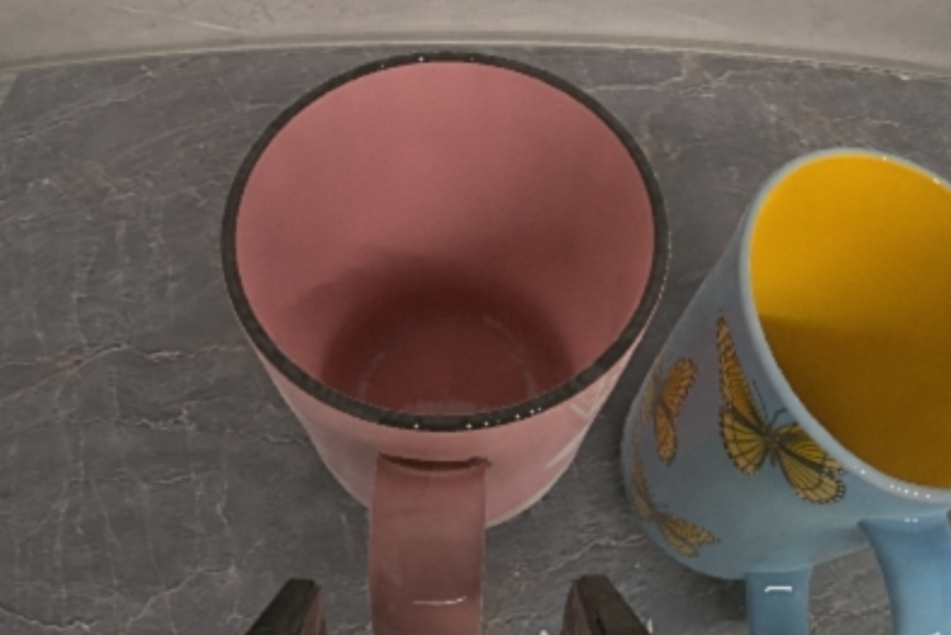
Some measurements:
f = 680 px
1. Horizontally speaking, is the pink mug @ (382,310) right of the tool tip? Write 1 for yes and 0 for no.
0
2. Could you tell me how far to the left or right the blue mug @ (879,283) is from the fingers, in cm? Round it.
About 13 cm right.
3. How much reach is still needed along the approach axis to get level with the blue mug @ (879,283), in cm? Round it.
Close to 9 cm.
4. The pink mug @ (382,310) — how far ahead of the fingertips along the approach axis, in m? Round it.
I'd say 0.14 m.
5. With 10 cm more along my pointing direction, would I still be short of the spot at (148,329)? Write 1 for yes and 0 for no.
1
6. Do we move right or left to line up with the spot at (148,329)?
Left, I think.
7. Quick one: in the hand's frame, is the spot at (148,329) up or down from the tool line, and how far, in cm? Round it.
It's 4 cm down.
